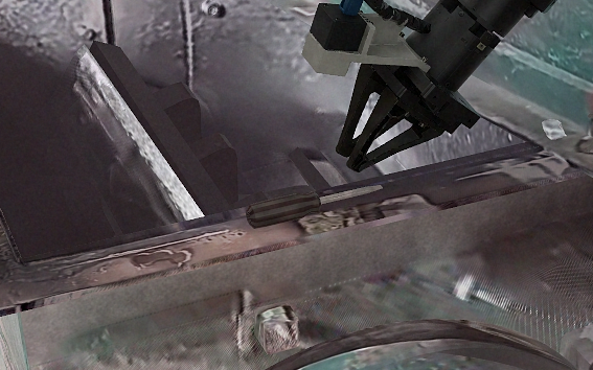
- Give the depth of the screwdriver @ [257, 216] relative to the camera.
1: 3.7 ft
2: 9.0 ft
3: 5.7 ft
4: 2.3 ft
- 1
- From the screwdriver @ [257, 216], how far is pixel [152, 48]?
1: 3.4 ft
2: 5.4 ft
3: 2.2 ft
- 3
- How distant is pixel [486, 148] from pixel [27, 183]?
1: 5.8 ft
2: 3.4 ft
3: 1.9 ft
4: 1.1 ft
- 3
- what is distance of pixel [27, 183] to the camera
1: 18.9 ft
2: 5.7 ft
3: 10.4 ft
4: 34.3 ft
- 2
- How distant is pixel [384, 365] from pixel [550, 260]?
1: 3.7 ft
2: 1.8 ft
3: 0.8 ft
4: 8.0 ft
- 3
